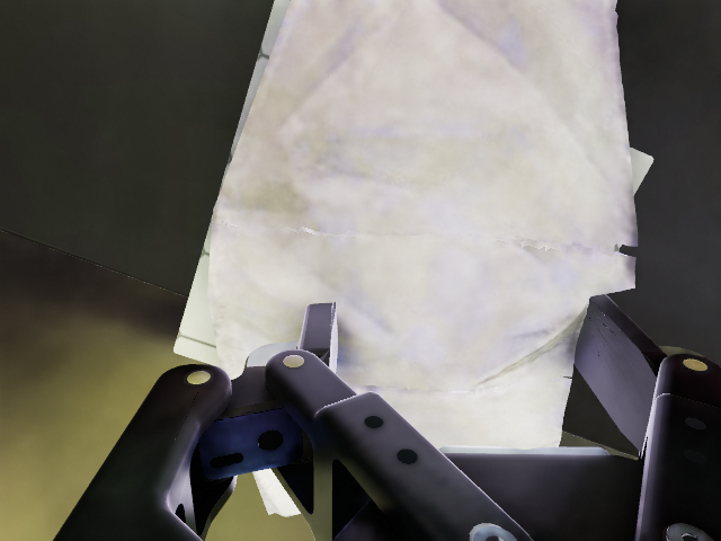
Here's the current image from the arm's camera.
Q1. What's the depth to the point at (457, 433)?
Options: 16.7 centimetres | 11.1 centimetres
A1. 16.7 centimetres

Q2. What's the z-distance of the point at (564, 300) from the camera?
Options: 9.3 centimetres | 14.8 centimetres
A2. 14.8 centimetres

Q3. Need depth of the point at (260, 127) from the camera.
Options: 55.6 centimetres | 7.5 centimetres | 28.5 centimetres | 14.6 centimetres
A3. 14.6 centimetres

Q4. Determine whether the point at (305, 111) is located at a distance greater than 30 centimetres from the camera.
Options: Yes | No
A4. No

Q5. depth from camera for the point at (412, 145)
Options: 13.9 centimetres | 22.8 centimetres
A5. 13.9 centimetres

